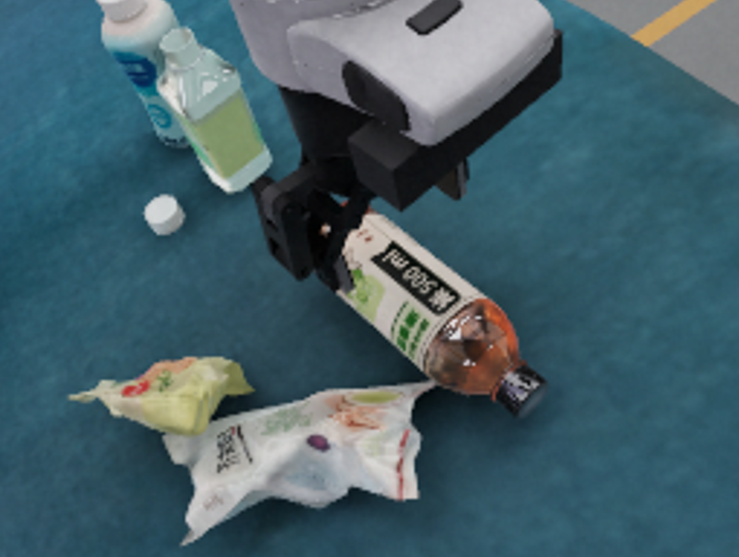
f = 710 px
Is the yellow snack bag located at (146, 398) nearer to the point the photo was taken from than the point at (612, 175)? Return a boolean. true
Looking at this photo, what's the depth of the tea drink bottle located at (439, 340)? 462 millimeters
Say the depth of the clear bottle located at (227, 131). 580 millimeters
